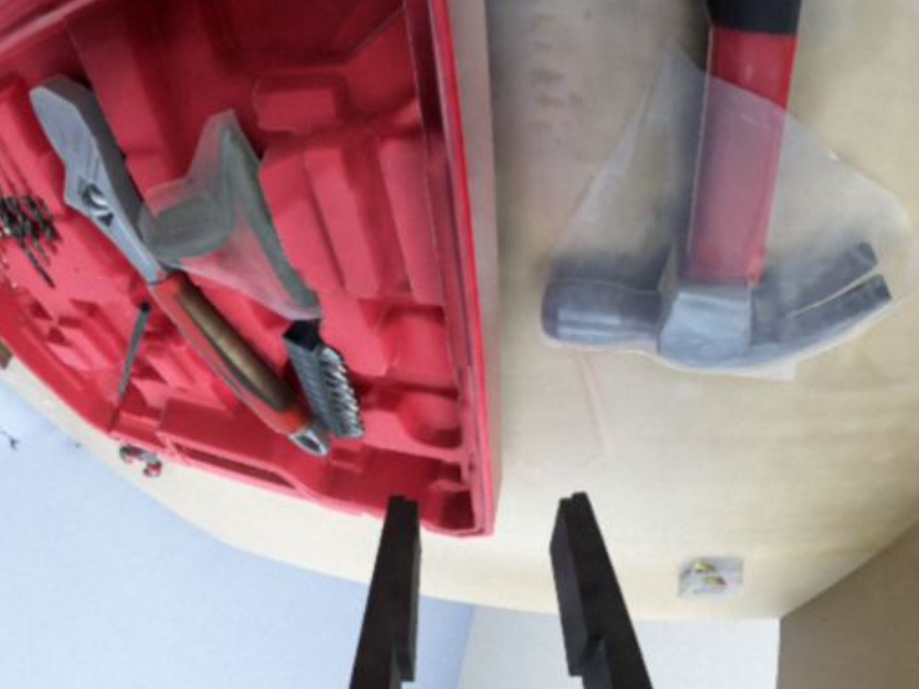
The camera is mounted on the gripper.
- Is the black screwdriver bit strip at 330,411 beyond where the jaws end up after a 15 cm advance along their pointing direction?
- No
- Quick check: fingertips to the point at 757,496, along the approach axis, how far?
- 8.4 cm
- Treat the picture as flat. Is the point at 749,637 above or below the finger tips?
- Below
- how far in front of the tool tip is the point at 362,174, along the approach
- 2.8 cm
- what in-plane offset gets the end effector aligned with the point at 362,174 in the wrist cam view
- 3.0 cm to the left; 8.4 cm up
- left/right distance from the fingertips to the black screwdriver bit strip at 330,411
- 6.0 cm to the left
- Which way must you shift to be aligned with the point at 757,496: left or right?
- Right
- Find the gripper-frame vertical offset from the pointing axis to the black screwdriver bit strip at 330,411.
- 2.1 cm down
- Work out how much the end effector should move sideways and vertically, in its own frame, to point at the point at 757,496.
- 17.0 cm to the right; 9.8 cm down
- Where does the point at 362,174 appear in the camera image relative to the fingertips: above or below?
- Above
